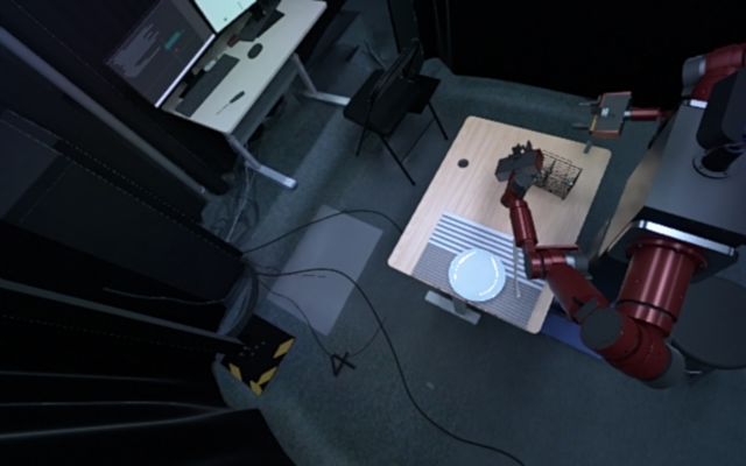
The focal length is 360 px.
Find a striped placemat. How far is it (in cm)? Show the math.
Location: (466, 233)
Opposite edges: (429, 240), (540, 293)
Size in the image = √((540 − 429)² + (293 − 240)²) = 123 px
Real size ≈ 44.7 cm
Distance = focal length × real size ÷ size in the image = 360 × 44.7 ÷ 123 = 130.8 cm
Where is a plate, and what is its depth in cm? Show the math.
Location: (490, 275)
Opposite edges: (449, 274), (505, 274)
Size in the image = 505 − 449 = 56 px
Real size ≈ 20.1 cm
Distance = focal length × real size ÷ size in the image = 360 × 20.1 ÷ 56 = 129.2 cm
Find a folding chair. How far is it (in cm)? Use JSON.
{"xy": [378, 112], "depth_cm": 211.3}
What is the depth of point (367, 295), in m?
2.093
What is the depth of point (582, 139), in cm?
216.3
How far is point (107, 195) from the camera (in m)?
1.461
